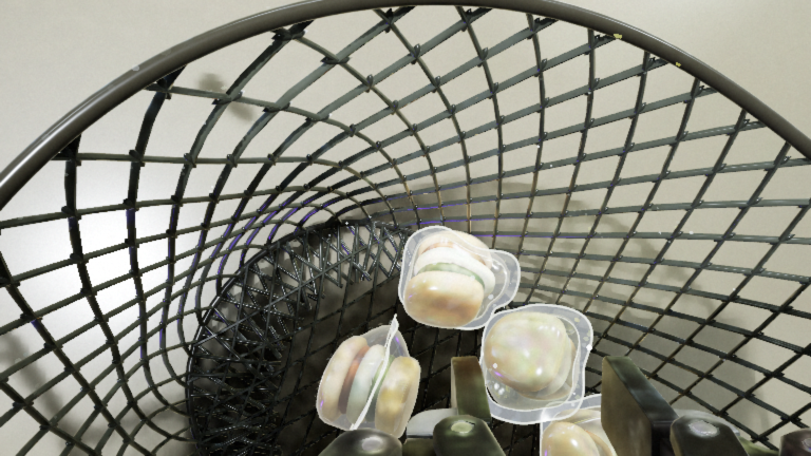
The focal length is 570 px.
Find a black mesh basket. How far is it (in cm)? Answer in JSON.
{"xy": [121, 89], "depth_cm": 7.9}
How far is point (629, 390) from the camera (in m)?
0.137
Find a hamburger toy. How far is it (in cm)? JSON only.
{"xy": [436, 264], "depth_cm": 16.7}
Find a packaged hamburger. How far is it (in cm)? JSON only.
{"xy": [360, 379], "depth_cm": 16.0}
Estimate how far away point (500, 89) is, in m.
0.118
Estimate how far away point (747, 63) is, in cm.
24.4
